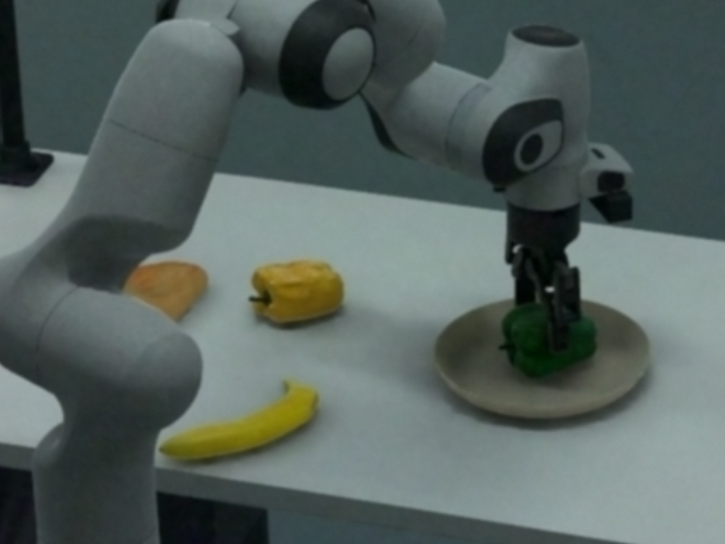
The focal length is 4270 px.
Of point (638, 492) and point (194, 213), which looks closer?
point (194, 213)

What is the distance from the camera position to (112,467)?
3803mm

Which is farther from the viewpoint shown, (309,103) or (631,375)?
(631,375)

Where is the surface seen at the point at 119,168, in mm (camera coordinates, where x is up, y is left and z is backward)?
(90, 213, -3744)

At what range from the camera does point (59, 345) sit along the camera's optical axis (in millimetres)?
3749

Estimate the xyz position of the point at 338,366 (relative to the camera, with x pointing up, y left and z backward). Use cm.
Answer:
(-9.7, 2.5, -438.9)

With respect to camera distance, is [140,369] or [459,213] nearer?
[140,369]

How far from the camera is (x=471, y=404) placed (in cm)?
431.5

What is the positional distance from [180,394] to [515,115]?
562 millimetres

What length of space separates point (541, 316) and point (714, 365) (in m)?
0.189

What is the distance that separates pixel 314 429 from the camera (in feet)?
14.051

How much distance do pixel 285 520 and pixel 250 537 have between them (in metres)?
0.536

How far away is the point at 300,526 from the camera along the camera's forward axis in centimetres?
561.0

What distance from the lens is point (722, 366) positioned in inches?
171.78

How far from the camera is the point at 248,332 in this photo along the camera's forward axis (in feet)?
14.619

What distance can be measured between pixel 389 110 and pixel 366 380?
0.333 meters

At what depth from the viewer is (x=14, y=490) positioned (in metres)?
5.027

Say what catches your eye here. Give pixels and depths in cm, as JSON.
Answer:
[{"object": "yellow pepper", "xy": [310, 282], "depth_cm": 444.2}, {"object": "yellow banana", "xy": [296, 414], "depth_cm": 426.4}]
